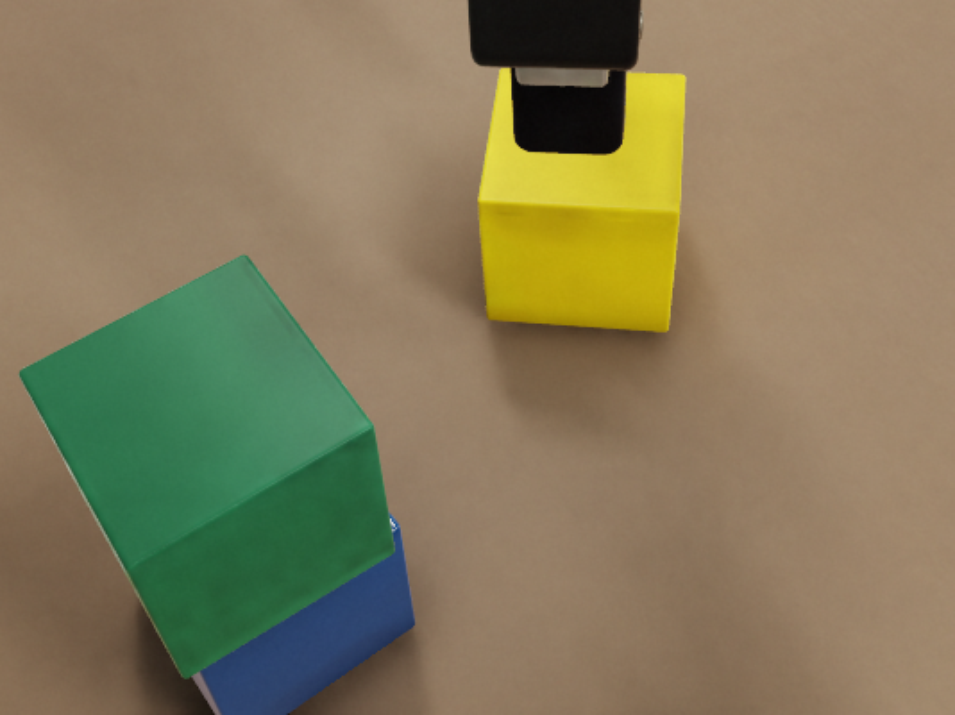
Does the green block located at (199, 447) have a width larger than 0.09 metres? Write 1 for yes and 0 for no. 0
